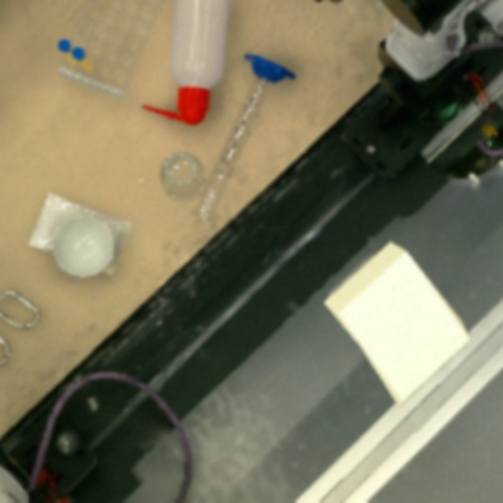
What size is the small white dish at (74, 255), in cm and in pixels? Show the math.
Real size ~ 6.6 cm
Edges: (51, 246), (114, 246)
Apparent size = 114 - 51 = 63 px
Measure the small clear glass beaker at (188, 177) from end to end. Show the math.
Real size ~ 4.6 cm
Edges: (160, 177), (205, 177)
Apparent size = 205 - 160 = 45 px
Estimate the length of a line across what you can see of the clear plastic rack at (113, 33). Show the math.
Real size ~ 7.9 cm
Edges: (80, 15), (147, 44)
Apparent size = sqrt((147 - 80)**2 + (44 - 15)**2) = 73 px
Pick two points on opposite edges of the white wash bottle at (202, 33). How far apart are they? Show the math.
Real size ~ 5.6 cm
Edges: (172, 31), (225, 36)
Apparent size = sqrt((225 - 172)**2 + (36 - 31)**2) = 53 px
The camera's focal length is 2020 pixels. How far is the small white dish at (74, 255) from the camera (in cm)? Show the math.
Distance = focal length * real size / apparent size = 2020 * 6.6 / 63 = 211.6 cm
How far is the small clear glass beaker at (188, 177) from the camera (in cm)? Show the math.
Distance = focal length * real size / apparent size = 2020 * 4.6 / 45 = 206.5 cm
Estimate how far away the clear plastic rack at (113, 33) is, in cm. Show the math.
Distance = focal length * real size / apparent size = 2020 * 7.9 / 73 = 218.6 cm
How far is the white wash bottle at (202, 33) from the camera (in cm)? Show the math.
Distance = focal length * real size / apparent size = 2020 * 5.6 / 53 = 213.4 cm
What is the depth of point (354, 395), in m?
2.07
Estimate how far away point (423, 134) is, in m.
2.10
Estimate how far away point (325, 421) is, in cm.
206.7
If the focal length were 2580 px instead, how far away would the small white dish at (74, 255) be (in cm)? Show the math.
Distance = focal length * real size / apparent size = 2580 * 6.6 / 63 = 270.3 cm
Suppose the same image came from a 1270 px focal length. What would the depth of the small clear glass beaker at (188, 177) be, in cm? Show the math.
Distance = focal length * real size / apparent size = 1270 * 4.6 / 45 = 129.8 cm
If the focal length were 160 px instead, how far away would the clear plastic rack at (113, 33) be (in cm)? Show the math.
Distance = focal length * real size / apparent size = 160 * 7.9 / 73 = 17.3 cm
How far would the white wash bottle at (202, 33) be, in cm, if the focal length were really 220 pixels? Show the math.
Distance = focal length * real size / apparent size = 220 * 5.6 / 53 = 23.2 cm
